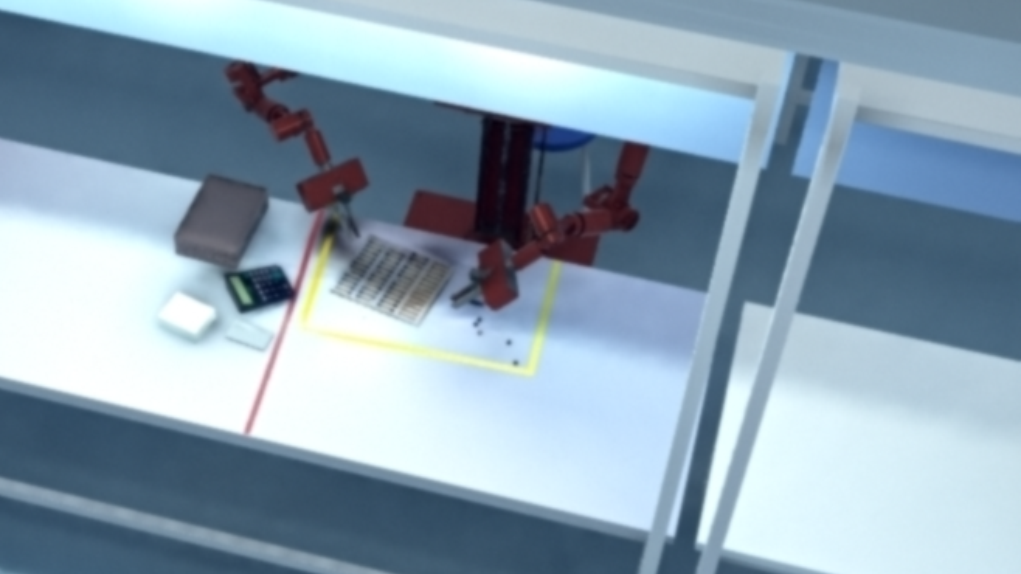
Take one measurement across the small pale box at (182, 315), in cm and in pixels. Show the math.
Actual size ≈ 11.9 cm
Endpoints: (164, 306), (208, 328)
Apparent size = sqrt((208 - 164)^2 + (328 - 306)^2) = 49 px
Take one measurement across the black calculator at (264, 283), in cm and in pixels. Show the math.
Actual size ≈ 15.1 cm
Endpoints: (229, 295), (286, 277)
Apparent size = sqrt((286 - 229)^2 + (295 - 277)^2) = 60 px
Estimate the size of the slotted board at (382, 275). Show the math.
Actual size ≈ 24.3 cm
Endpoints: (349, 262), (437, 298)
Apparent size = sqrt((437 - 349)^2 + (298 - 262)^2) = 95 px
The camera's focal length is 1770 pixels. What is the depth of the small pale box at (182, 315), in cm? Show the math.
Distance from the camera = focal length * actual size / apparent size = 1770 * 11.9 / 49 = 429.9 cm
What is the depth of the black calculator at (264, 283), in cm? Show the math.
Distance from the camera = focal length * actual size / apparent size = 1770 * 15.1 / 60 = 445.4 cm
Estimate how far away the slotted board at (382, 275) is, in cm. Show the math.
Distance from the camera = focal length * actual size / apparent size = 1770 * 24.3 / 95 = 452.7 cm
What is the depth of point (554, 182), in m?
5.656
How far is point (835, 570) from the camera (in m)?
3.912
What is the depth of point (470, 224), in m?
5.177
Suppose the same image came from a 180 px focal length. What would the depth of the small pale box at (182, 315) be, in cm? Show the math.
Distance from the camera = focal length * actual size / apparent size = 180 * 11.9 / 49 = 43.7 cm
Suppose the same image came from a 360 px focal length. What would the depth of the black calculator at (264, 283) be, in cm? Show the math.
Distance from the camera = focal length * actual size / apparent size = 360 * 15.1 / 60 = 90.6 cm
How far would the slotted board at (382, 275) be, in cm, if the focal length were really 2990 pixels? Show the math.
Distance from the camera = focal length * actual size / apparent size = 2990 * 24.3 / 95 = 764.8 cm
